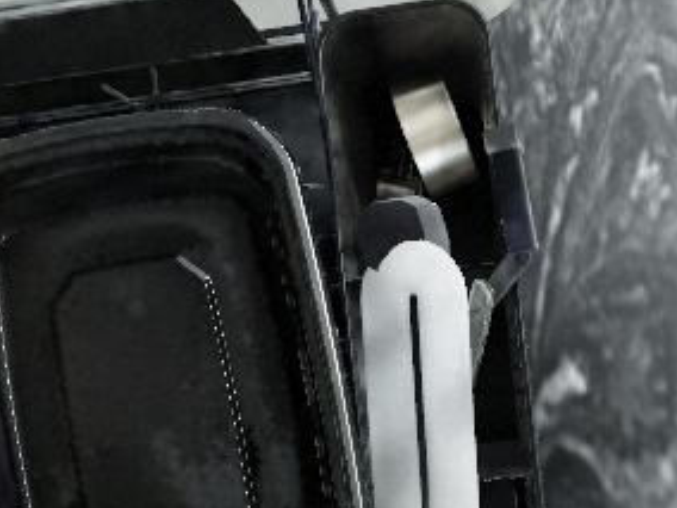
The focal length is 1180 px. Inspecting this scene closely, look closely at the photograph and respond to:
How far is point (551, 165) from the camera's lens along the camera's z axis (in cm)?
55.8

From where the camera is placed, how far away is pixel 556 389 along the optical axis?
0.551m

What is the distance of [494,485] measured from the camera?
1.756 feet

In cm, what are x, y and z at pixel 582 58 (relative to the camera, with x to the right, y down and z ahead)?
(11.5, -9.1, 56.0)

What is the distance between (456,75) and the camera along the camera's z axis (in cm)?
50.5

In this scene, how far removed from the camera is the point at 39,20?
0.441m

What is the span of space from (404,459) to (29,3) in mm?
331

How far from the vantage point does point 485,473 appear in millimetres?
397

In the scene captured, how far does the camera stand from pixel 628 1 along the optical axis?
0.559 meters

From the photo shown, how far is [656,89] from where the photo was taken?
554 millimetres

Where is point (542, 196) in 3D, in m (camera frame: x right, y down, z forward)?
(0.096, -0.027, 0.558)

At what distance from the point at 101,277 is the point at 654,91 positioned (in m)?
0.272
